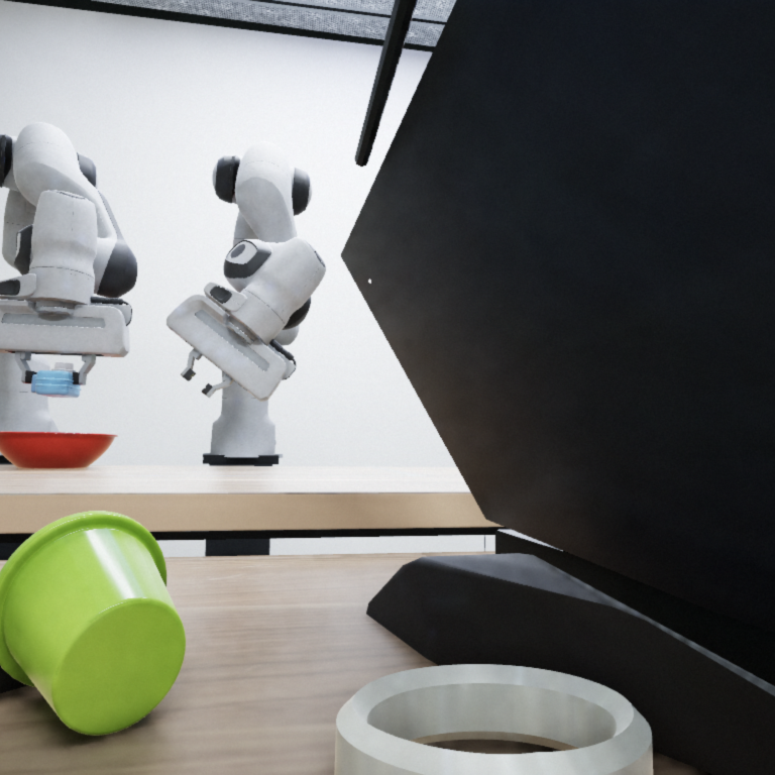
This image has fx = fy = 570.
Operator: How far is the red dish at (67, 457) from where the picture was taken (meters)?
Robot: 0.792 meters
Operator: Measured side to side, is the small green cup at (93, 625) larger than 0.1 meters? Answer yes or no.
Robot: no
